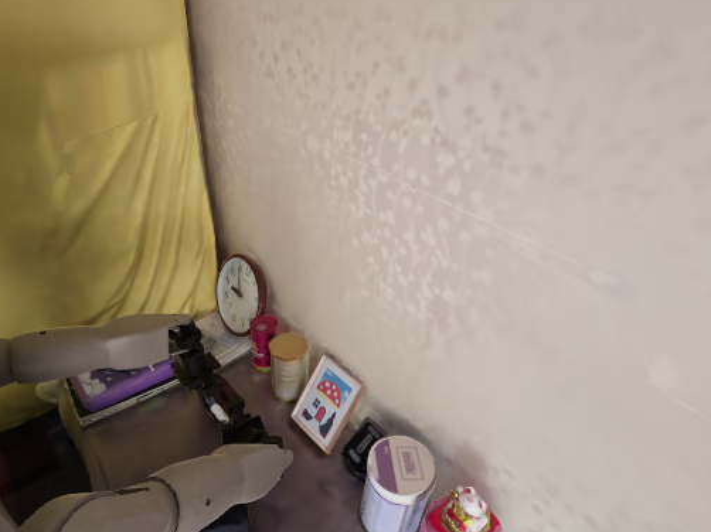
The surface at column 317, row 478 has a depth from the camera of 36 inches.
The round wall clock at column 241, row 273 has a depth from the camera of 49 inches.
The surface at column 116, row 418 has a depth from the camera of 39 inches.
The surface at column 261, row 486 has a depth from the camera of 28 inches.
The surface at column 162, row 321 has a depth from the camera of 34 inches.
